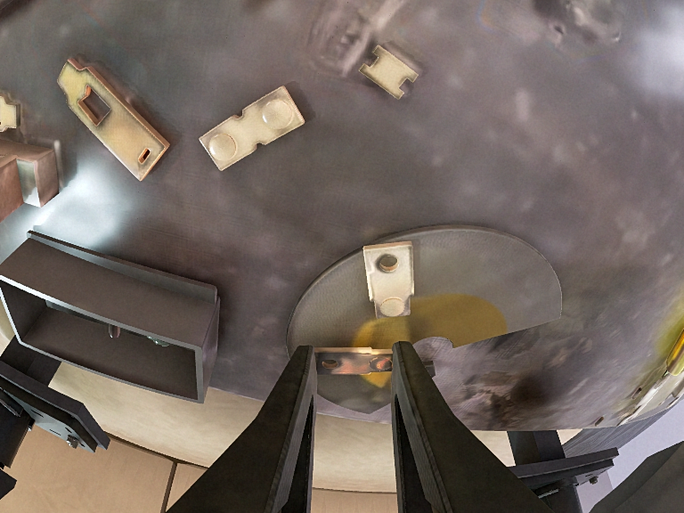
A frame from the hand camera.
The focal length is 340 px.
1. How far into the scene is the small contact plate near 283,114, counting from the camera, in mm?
The depth is 66 mm.
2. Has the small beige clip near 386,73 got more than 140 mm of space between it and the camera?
Nope
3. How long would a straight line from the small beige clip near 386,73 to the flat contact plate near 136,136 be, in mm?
roughly 60 mm
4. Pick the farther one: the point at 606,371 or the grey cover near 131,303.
My answer is the point at 606,371.
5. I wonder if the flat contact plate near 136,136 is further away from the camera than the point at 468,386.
Nope
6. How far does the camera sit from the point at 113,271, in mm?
Depth: 91 mm.
